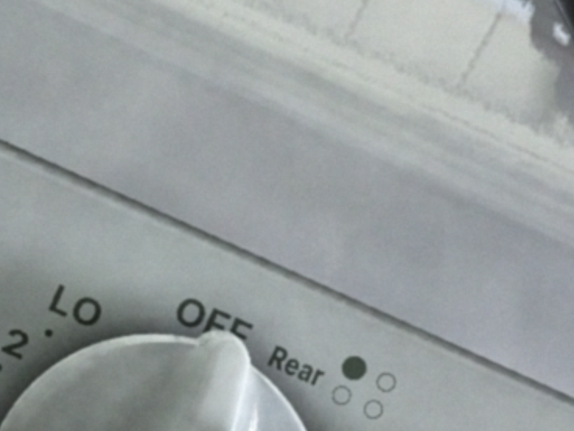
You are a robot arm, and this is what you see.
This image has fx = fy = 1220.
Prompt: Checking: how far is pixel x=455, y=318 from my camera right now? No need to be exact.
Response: about 19 centimeters

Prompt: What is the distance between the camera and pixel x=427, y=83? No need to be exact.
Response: about 21 centimeters

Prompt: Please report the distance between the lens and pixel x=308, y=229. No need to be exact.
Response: about 19 centimeters

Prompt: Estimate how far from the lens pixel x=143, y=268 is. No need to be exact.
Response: about 19 centimeters

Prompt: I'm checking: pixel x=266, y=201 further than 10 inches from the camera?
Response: no

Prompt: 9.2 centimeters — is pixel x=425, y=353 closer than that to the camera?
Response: no

